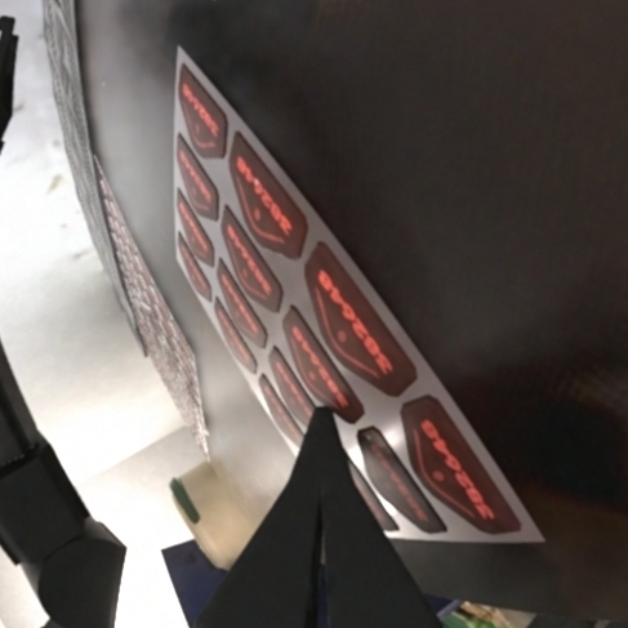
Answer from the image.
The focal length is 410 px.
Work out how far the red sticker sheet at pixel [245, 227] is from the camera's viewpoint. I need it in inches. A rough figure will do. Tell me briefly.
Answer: Along the camera's viewing axis, the red sticker sheet at pixel [245, 227] is 5 in out.
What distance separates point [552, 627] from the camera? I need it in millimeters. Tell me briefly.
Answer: From where the picture was taken, point [552, 627] is about 313 mm away.
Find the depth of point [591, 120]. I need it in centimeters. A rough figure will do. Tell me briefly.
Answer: The distance between the lens and point [591, 120] is 3 cm.
